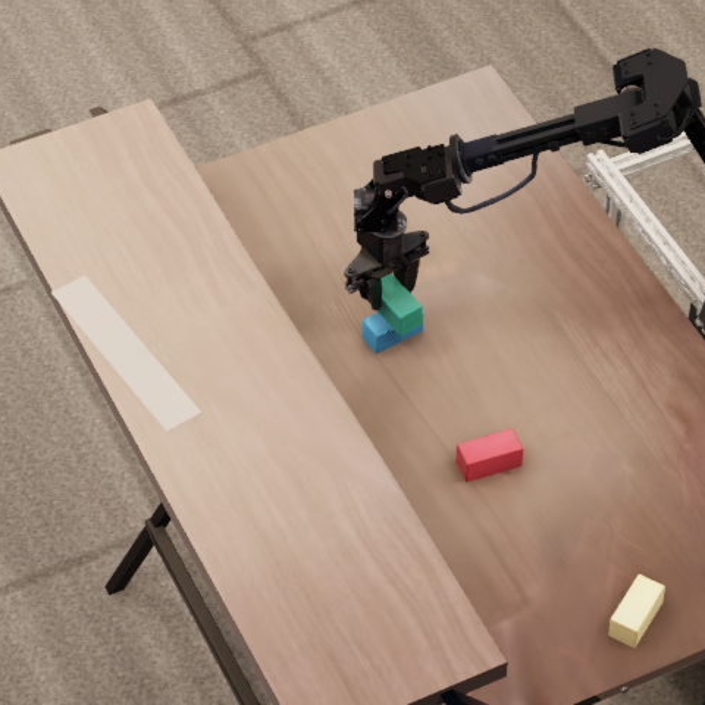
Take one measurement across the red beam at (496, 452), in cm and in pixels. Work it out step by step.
Physical size ≈ 6.7 cm
Endpoints: (456, 464), (521, 445)
Apparent size = sqrt((521 - 456)^2 + (464 - 445)^2) = 68 px
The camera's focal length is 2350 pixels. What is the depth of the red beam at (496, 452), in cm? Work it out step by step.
Depth = focal length * physical size / apparent size = 2350 * 6.7 / 68 = 231.5 cm
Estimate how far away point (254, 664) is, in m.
2.088
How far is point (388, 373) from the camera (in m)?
2.451
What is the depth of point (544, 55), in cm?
380.1
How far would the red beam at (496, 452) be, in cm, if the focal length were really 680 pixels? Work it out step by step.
Depth = focal length * physical size / apparent size = 680 * 6.7 / 68 = 67.0 cm
